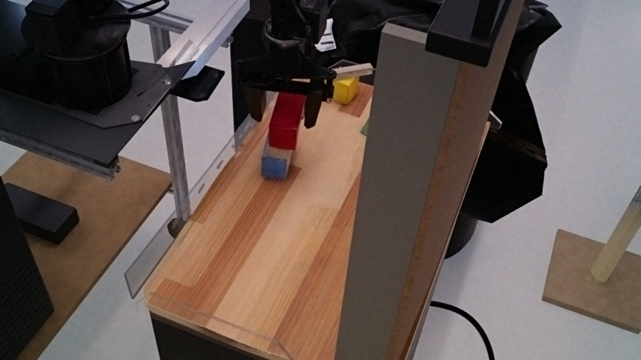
The blue block at [271, 164] from the spot at pixel [578, 302], distance?
Approx. 80.9 cm.
The spot at pixel [512, 52] and the blue block at [271, 164]: which one is nearer to the camera?
The blue block at [271, 164].
Taking 130 cm as the threshold, is the long rectangular block at [368, 70] beyond it from the camera? (Y/N)
N.
I want to know how far the yellow cube at [348, 89] is from the camera.
Approx. 82.4 cm.
does the spot at pixel [461, 110] sit further than 64 cm away from the lens
(Y/N)
N.
Is the spot at pixel [69, 180] more remote from the camera than the spot at pixel [35, 267]? (Y/N)
Y.
For this image, is the camera closer to the spot at pixel [161, 189] or not, when compared with the spot at pixel [218, 193]? (Y/N)
N.
Give me the depth of the spot at pixel [578, 302].
Approx. 129.2 cm.
